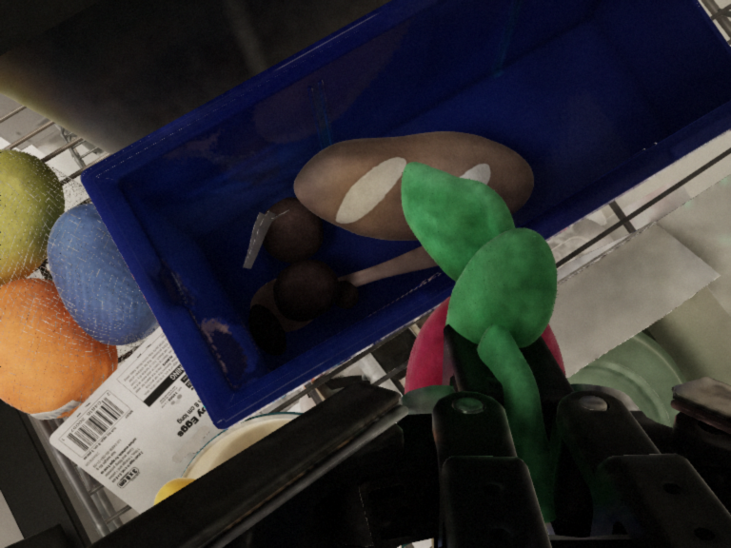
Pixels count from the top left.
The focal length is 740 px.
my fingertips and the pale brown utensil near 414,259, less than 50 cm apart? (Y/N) Y
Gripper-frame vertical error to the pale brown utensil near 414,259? Move 6.2 cm down.
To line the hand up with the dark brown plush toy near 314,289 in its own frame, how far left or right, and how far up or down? Shift 5.8 cm left and 6.7 cm down.
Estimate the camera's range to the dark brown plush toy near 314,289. It's about 41.4 cm away.
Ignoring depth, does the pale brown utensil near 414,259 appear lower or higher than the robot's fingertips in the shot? In the shot, the pale brown utensil near 414,259 appears higher than the robot's fingertips.
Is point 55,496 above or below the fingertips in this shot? Point 55,496 appears below the fingertips in the shot.
